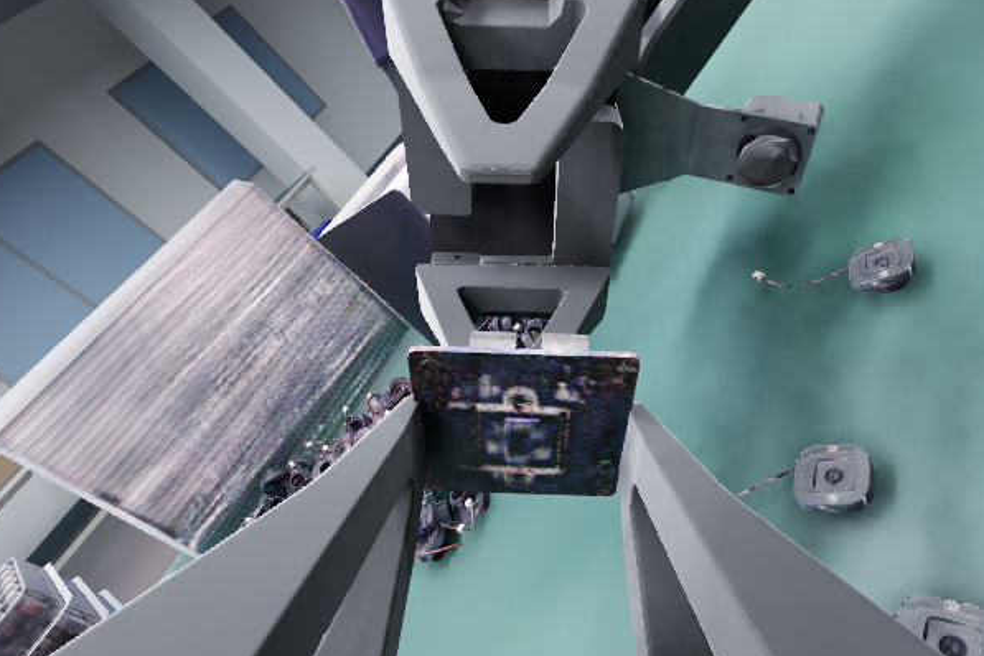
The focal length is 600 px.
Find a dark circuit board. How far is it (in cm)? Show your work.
Pixel: (488, 434)
Opposite edges: (420, 409), (629, 416)
Size in the image = sqrt((629 - 420)^2 + (416 - 409)^2) = 209 px
True size: about 3.7 cm
Depth = focal length * true size / size in the image = 600 * 3.7 / 209 = 10.6 cm
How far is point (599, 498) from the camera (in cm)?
29.6
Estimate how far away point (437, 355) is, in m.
0.097
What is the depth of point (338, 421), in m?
0.579
